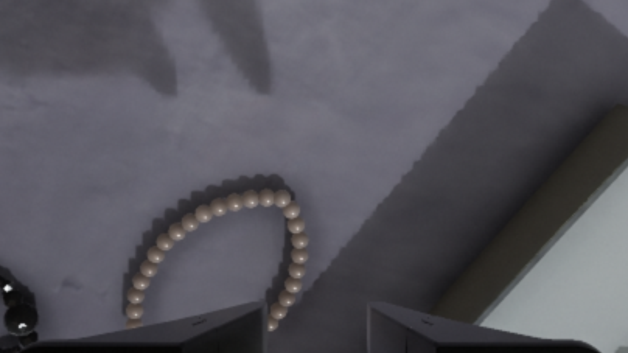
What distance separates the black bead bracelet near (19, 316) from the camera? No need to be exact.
approximately 25 centimetres
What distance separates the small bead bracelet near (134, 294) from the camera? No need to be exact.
approximately 25 centimetres
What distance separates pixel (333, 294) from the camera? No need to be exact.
approximately 25 centimetres
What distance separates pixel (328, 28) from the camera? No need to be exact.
approximately 23 centimetres
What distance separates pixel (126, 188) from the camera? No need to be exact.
approximately 25 centimetres
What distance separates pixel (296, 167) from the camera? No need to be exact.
approximately 24 centimetres
